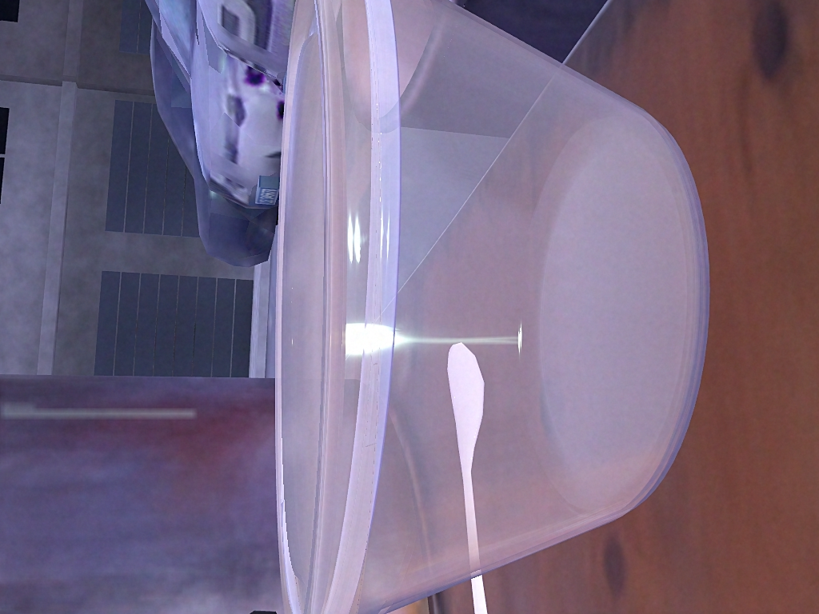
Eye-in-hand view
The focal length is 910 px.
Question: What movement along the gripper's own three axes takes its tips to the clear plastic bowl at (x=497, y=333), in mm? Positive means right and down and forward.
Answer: 23, -20, 42

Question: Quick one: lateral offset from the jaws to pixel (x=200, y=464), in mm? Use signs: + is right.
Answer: -64

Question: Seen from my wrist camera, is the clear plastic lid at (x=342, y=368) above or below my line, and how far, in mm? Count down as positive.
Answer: -22

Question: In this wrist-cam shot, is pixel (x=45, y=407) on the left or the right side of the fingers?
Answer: left

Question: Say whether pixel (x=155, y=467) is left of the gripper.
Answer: yes

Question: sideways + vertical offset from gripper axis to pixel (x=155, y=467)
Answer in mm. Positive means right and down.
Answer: -80, 114

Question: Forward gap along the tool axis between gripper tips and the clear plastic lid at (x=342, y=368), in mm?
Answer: 29

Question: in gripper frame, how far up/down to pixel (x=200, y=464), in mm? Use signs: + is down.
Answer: 116

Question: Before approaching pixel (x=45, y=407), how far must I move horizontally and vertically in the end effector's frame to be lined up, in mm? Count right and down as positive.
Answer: -131, 107

